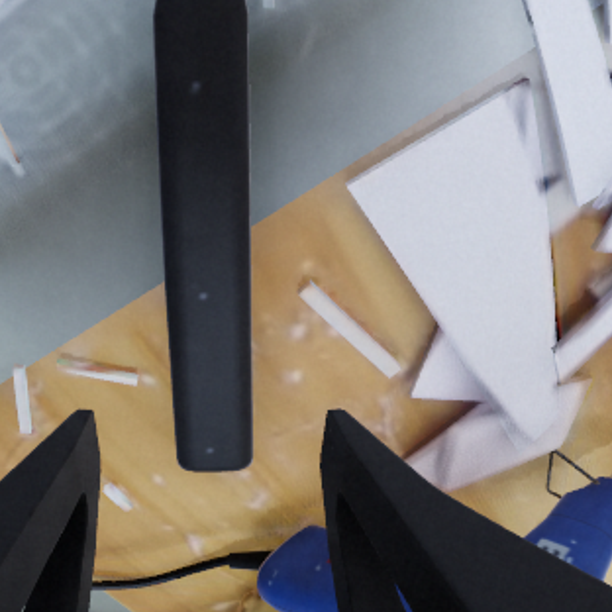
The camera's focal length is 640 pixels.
> At what distance from the camera does the surface at [548, 89] appear?
157 mm.
> Work out how far the surface at [587, 385] is from the camera's viewpoint.
216 mm.
> Estimate the real-world distance between the surface at [8, 218] and the surface at [140, 269].
39 mm.
> Estimate the true distance between the surface at [548, 89] and the surface at [53, 236].
140 mm.
> Which has more distance from the camera: the surface at [140, 269] or the surface at [359, 444]?
The surface at [140, 269].
